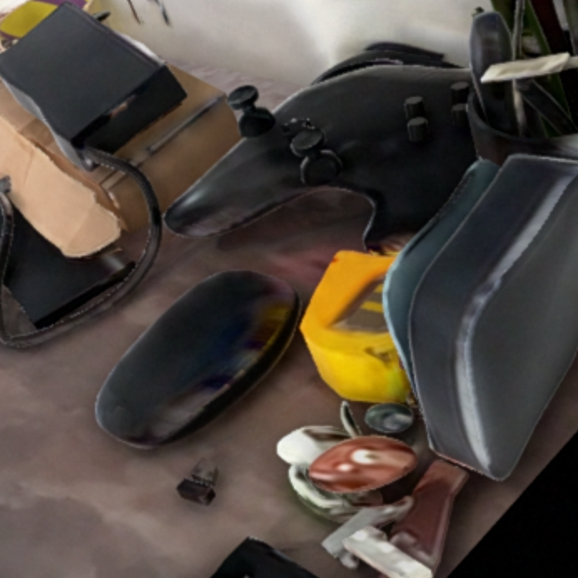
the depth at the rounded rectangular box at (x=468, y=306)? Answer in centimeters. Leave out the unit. 31.6
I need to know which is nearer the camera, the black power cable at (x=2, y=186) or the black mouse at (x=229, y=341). black mouse
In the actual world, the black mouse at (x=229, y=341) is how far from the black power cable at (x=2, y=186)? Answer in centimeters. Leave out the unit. 26.1
